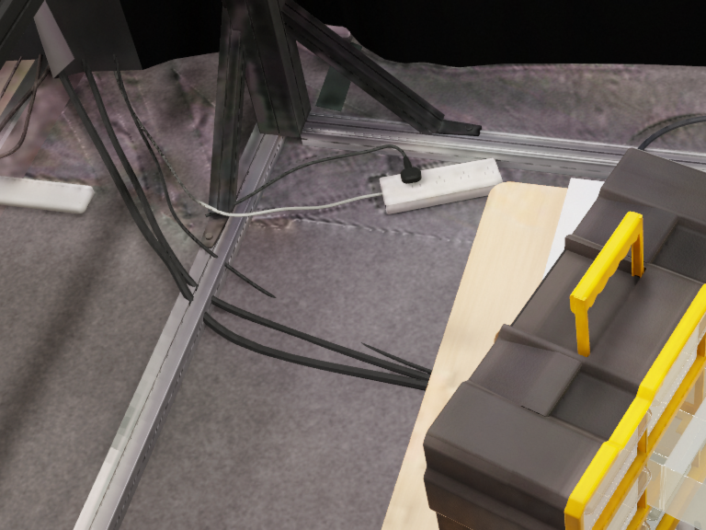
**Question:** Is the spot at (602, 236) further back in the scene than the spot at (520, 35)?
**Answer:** No.

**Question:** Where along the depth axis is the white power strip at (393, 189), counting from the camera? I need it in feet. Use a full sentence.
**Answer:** From where the picture was taken, the white power strip at (393, 189) is about 8.9 feet away.

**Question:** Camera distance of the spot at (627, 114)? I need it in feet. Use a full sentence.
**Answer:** Measured from the camera, the spot at (627, 114) is 9.2 feet away.

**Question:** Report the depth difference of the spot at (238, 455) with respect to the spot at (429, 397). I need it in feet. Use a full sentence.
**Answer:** The camera's distance to the spot at (238, 455) is greater than its distance to the spot at (429, 397) by 2.4 feet.

